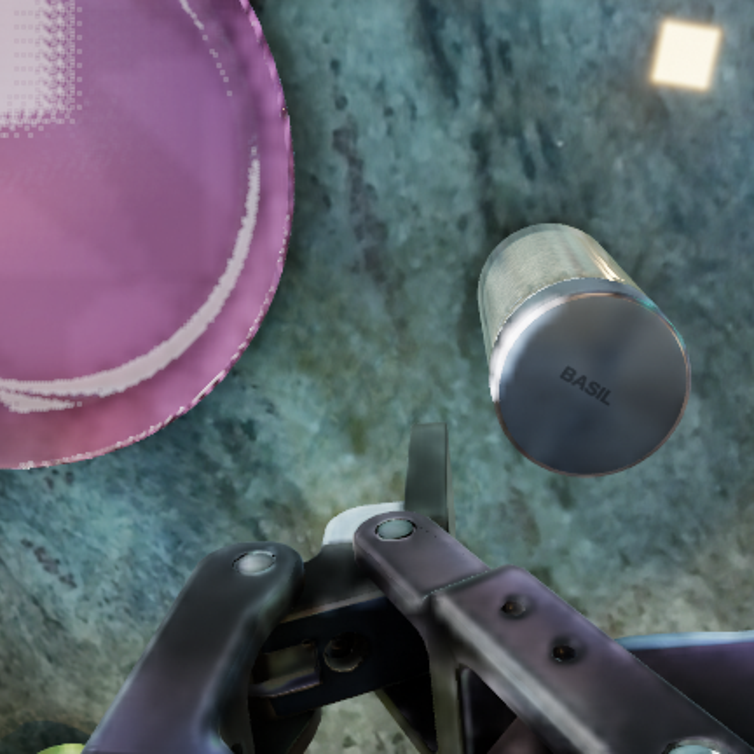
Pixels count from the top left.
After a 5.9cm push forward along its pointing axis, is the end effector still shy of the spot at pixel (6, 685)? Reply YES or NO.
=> YES
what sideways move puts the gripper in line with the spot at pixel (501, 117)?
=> left by 1.6cm
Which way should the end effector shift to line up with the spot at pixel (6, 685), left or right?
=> left
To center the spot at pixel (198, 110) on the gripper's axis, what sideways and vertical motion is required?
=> left by 10.6cm, up by 5.9cm
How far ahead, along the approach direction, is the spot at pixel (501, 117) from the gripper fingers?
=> 11.1cm
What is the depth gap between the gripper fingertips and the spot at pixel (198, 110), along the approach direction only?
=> 10.9cm
